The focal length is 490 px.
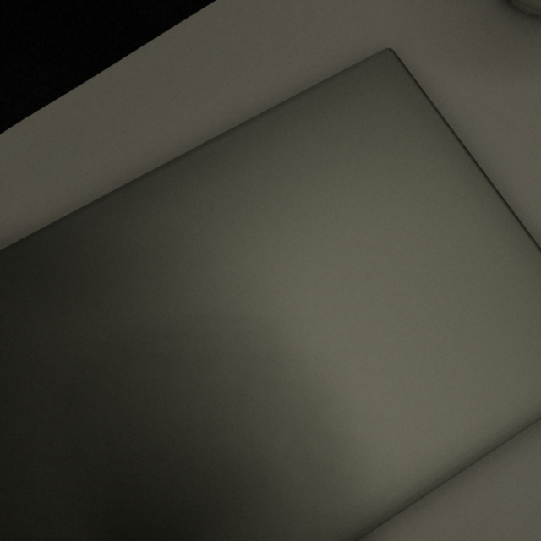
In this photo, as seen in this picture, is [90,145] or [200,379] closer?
[200,379]

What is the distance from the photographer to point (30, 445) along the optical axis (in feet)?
0.82

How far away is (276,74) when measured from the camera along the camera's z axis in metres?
0.33

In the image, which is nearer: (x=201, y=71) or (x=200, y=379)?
(x=200, y=379)

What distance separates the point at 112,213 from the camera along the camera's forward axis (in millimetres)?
279

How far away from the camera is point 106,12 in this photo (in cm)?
115.8

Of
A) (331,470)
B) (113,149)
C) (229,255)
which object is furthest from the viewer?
(113,149)

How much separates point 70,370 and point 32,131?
6.30 inches

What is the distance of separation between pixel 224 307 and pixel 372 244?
0.292 feet

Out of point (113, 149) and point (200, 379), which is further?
point (113, 149)

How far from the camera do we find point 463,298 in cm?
26.9

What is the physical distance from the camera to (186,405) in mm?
255

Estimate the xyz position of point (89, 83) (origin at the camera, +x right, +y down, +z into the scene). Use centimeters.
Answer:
(-11.9, -12.3, 32.5)

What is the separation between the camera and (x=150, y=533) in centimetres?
24.1

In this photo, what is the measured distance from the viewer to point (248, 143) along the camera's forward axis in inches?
11.39

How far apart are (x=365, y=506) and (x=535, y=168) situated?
22.7 centimetres

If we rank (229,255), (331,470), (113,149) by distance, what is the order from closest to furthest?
(331,470) < (229,255) < (113,149)

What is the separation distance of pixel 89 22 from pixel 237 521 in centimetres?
121.8

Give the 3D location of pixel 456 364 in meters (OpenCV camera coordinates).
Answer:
(0.098, 0.050, 0.261)

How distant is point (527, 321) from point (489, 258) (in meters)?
0.04

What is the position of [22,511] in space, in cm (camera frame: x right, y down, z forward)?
(-12.2, 11.9, 24.3)

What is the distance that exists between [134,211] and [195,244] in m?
0.04

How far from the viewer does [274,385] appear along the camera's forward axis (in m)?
0.26
